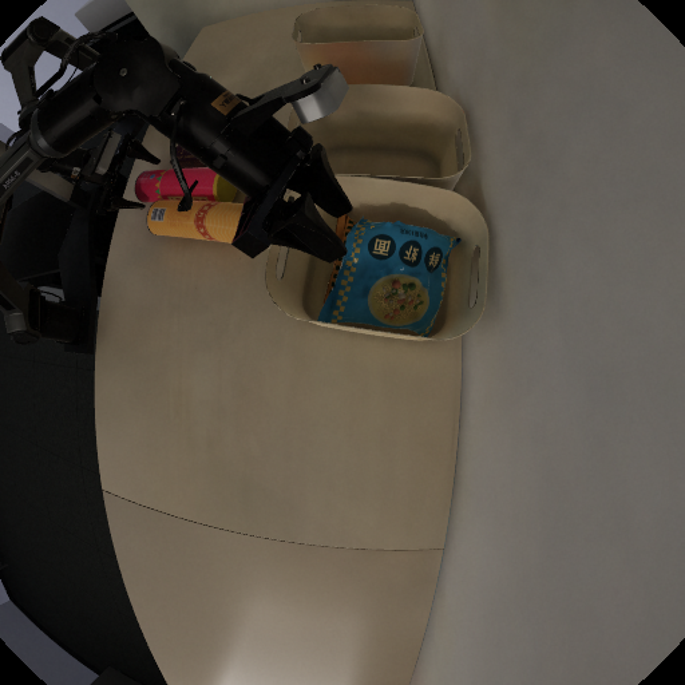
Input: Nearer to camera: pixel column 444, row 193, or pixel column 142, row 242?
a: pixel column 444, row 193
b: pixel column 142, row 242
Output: a
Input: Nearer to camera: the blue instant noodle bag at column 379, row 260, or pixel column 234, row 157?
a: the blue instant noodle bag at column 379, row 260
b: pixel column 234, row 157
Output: b
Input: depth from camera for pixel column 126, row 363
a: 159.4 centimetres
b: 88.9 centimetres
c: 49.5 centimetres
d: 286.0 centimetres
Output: c
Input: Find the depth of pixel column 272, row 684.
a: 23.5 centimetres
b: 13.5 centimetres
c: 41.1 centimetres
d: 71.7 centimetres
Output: c
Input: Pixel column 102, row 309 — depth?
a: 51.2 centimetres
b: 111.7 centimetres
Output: a
